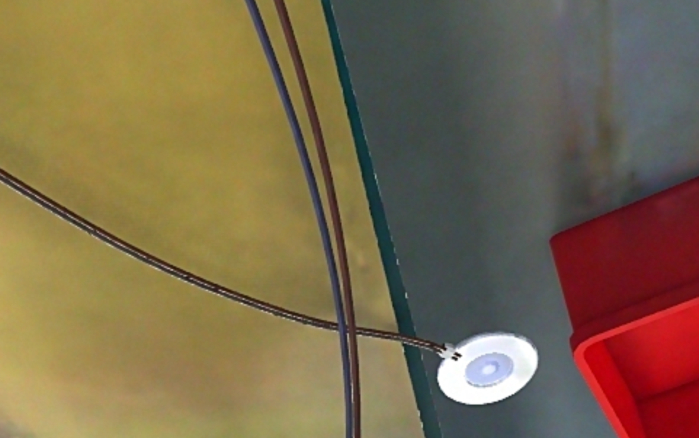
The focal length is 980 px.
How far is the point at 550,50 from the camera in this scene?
101.4cm

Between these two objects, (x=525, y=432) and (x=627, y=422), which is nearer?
(x=627, y=422)

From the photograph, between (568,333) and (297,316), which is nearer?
(297,316)

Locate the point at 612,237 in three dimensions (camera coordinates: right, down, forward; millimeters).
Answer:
(310, 22, 1156)

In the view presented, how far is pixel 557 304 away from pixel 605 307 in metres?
0.203

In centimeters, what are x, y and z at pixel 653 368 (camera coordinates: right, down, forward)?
(43.5, 21.4, 140.6)

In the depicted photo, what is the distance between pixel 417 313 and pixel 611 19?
469 mm

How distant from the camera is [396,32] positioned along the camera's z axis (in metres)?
0.983

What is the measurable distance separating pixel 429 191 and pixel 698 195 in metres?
0.312

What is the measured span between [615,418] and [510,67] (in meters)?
0.453

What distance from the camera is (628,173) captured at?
3.756 feet

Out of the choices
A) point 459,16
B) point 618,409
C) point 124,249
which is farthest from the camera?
point 618,409

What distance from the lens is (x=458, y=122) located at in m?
1.070

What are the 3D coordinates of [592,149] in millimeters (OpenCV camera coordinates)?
(275, -79, 1113)

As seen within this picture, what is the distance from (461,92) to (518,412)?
23.93 inches

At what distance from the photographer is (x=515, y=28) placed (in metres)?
0.992

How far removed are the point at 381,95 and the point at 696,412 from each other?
0.719 metres

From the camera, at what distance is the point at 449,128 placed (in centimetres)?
107.4

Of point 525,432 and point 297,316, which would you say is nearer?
point 297,316

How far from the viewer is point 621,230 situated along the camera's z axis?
1157mm

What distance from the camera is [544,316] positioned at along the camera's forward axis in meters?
1.311

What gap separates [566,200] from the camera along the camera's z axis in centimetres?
116.5

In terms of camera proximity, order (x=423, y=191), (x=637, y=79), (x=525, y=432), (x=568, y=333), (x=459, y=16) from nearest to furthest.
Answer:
(x=459, y=16) < (x=637, y=79) < (x=423, y=191) < (x=568, y=333) < (x=525, y=432)
